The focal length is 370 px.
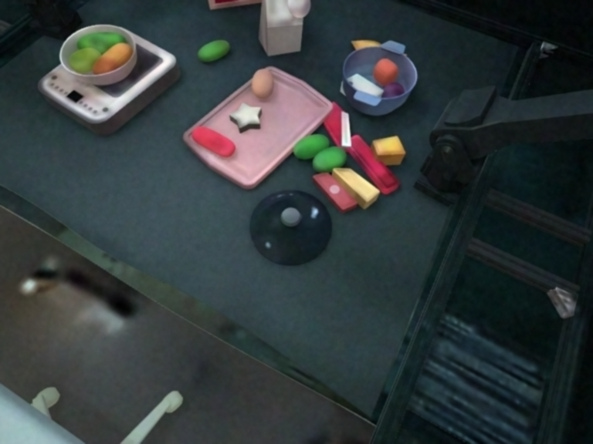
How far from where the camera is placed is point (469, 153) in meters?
0.46

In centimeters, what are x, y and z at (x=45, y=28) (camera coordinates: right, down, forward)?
(-46.1, -35.7, 68.2)

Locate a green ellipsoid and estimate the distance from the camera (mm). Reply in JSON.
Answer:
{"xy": [215, 48], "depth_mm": 668}

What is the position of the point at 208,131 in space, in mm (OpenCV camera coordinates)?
(-136, -141, 578)

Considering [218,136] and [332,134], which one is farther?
[332,134]

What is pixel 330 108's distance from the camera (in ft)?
2.06

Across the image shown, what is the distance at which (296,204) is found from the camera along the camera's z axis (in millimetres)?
541

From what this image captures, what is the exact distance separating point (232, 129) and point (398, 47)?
1.048ft

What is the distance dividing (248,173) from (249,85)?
0.18m

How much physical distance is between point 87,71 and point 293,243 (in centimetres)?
44.5

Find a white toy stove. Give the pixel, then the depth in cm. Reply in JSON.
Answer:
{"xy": [106, 119], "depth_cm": 58.2}

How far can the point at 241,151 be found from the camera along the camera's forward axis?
589 millimetres

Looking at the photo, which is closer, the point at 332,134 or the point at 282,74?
the point at 332,134

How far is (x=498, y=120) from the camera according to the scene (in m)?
0.42

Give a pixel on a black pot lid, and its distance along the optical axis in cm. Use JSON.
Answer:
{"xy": [303, 222], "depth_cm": 52.6}

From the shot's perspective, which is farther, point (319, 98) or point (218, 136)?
point (319, 98)

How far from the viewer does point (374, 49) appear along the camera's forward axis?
64.3 centimetres

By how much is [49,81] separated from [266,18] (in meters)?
0.37

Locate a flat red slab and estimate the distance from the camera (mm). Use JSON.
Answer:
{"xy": [365, 154], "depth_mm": 588}

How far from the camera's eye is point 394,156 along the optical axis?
576 mm

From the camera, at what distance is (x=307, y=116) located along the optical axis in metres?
0.62
